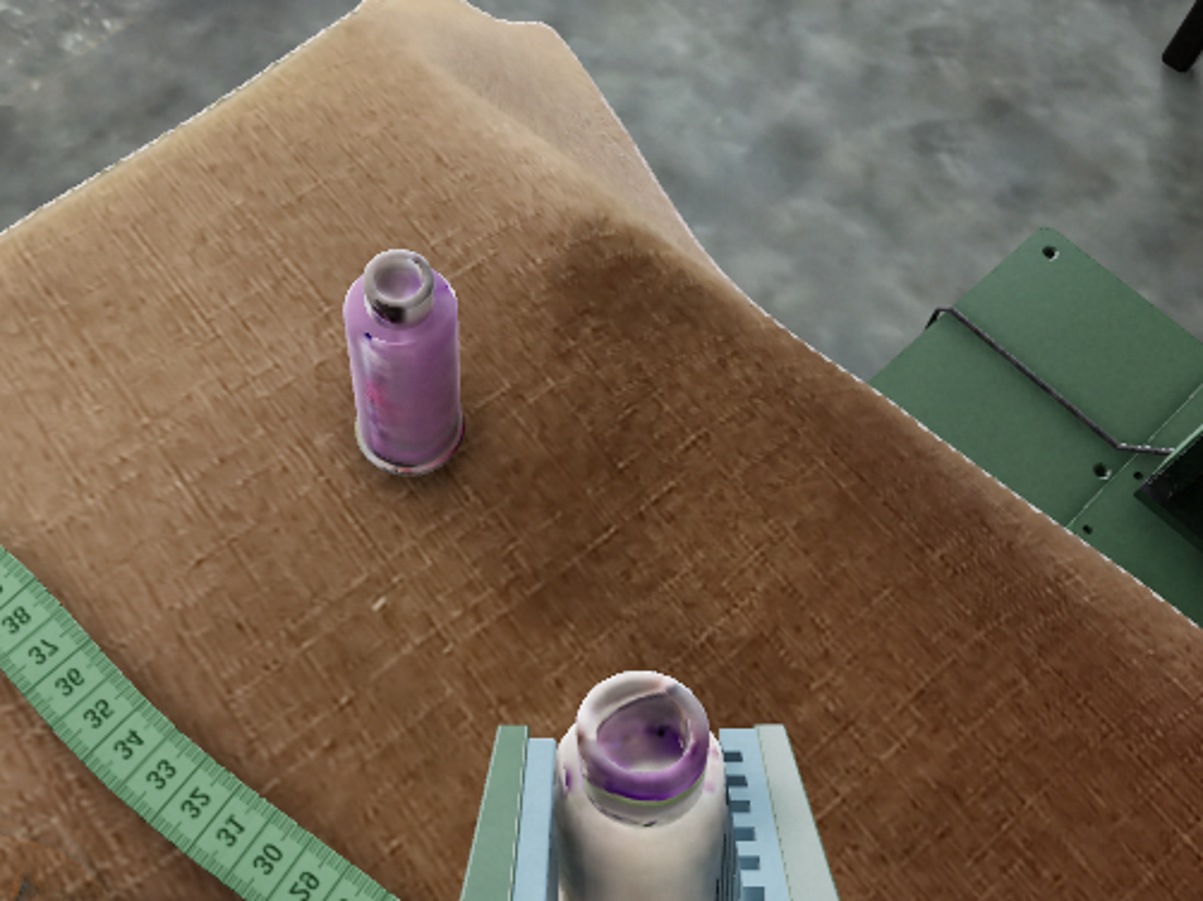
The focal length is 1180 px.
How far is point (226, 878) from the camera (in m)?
0.250
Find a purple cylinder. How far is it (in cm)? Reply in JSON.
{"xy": [430, 420], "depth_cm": 27.2}
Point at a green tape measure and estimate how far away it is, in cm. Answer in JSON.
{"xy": [240, 856], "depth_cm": 25.2}
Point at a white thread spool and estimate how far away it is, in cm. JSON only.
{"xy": [636, 782], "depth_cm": 11.6}
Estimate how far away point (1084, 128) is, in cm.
131.6
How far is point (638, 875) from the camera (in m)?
0.122
